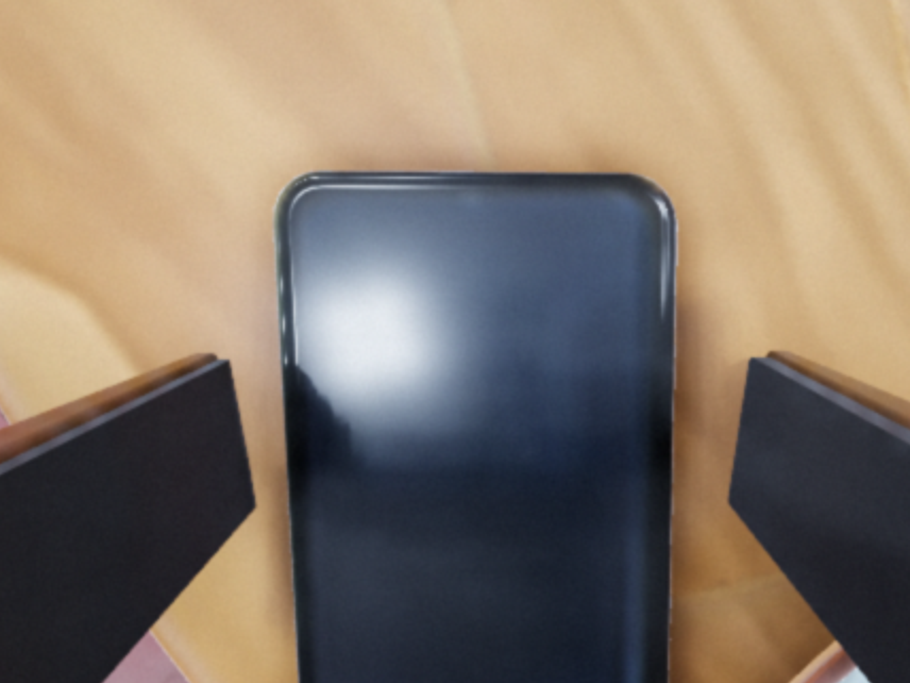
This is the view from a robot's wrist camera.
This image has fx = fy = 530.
**Question:** i need the depth for pixel column 407, row 518
**Answer:** 11.1 cm

**Question:** i need the depth for pixel column 581, row 452
**Answer:** 11.0 cm

**Question:** i need the depth for pixel column 553, row 284
**Answer:** 10.6 cm

**Question:** Determine the lateral and vertical displacement of the end effector required to align it with pixel column 553, row 284 in the gripper frame.
**Answer:** 1.2 cm right, 2.4 cm up

**Question:** Which way should you move, and how far in each direction, so you point directly at pixel column 407, row 518?
**Answer:** 1.9 cm left, 2.3 cm down

**Question:** Compared with the jaws, is pixel column 581, row 452 on the left or the right?
**Answer:** right

**Question:** vertical distance from gripper axis to pixel column 581, row 452 (gripper frame)?
**Answer:** 0.9 cm down

